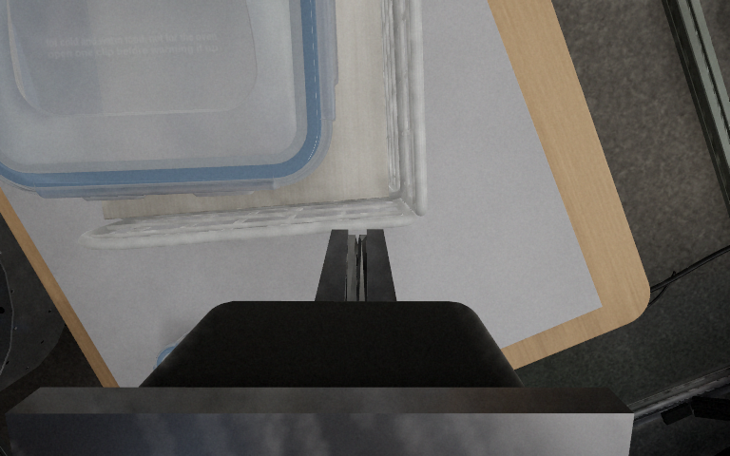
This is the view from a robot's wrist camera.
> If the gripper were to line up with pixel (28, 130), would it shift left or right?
left
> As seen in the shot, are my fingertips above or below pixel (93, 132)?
below
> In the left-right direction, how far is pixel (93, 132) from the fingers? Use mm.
left by 89mm
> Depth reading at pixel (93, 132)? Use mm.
141mm
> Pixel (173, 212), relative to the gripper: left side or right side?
left
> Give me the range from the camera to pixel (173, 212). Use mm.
215mm
